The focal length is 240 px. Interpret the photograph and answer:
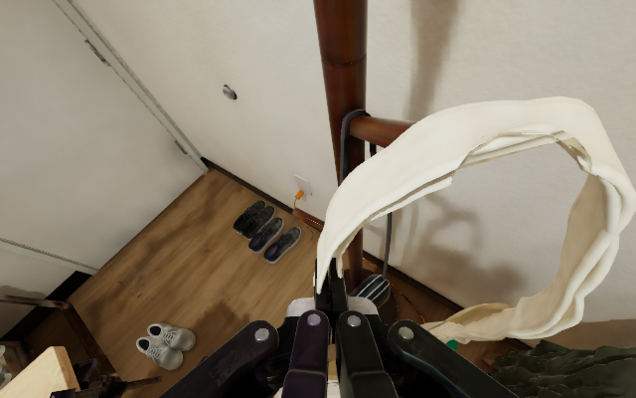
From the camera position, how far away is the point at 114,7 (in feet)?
2.83

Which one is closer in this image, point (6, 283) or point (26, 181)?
point (26, 181)

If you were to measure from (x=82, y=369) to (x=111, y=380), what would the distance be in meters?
0.99

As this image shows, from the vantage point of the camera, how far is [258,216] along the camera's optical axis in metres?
1.52

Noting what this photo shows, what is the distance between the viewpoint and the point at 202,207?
67.70 inches

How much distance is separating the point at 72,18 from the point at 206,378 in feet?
5.29

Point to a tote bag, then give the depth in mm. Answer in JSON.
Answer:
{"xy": [596, 238], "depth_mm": 58}

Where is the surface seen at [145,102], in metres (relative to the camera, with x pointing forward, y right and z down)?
(1.369, -0.984, -0.548)

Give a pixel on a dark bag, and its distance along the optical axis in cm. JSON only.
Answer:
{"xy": [370, 289], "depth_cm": 68.4}

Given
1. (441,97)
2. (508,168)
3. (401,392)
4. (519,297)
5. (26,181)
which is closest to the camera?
(401,392)

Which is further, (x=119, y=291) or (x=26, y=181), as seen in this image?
(x=119, y=291)

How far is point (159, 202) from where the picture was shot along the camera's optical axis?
5.606 feet

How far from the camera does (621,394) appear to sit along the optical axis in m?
0.40

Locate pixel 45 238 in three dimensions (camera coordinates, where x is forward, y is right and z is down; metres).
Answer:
(1.278, -1.454, 0.209)

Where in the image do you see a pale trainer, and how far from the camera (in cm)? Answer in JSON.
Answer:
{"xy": [160, 354], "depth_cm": 118.4}

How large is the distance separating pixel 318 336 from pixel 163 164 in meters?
1.87

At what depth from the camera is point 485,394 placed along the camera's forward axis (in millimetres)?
68

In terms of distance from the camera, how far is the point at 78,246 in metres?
1.42

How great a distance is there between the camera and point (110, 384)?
1.717 ft

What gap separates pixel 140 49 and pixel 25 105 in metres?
0.56
